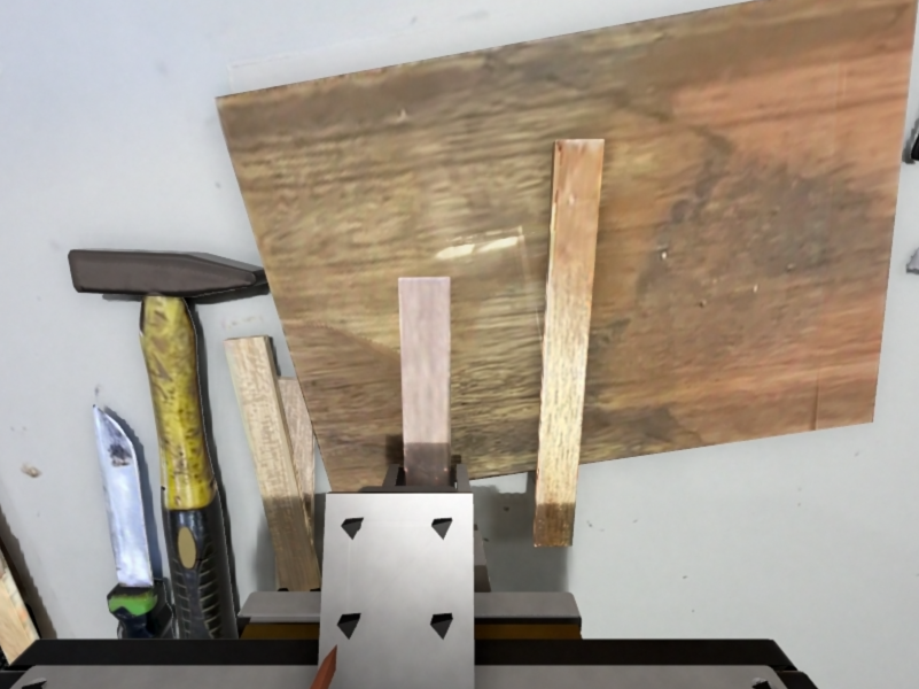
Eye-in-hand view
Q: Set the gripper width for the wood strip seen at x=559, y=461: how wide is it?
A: 2.2 centimetres.
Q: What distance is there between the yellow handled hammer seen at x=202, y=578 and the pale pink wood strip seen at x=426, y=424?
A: 17.7 centimetres.
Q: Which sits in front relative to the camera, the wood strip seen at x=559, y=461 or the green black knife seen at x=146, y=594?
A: The wood strip.
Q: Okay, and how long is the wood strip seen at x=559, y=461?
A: 19.9 centimetres.
